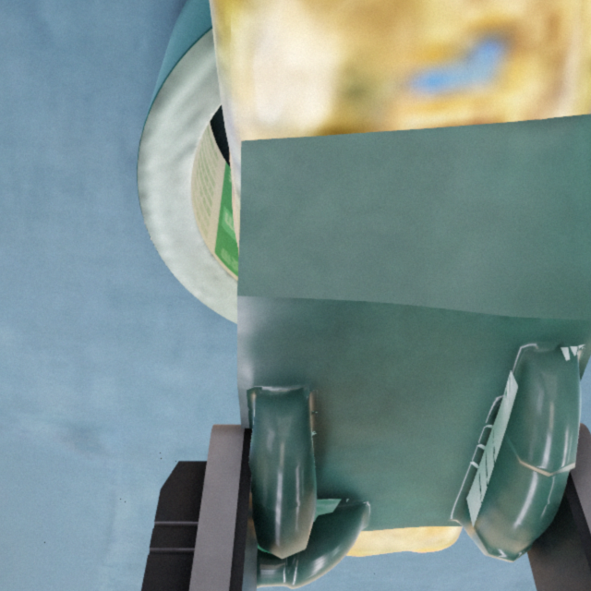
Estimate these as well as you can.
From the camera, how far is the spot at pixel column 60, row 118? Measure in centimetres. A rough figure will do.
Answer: 20
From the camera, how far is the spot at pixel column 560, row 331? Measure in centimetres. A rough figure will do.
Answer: 9
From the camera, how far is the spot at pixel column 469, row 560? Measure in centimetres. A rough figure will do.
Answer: 37
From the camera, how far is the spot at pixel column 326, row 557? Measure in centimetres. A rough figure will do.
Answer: 11
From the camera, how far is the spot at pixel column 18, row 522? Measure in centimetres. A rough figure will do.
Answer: 34
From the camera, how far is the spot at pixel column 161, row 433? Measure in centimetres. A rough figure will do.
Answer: 29
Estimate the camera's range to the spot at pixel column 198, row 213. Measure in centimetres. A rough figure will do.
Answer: 17
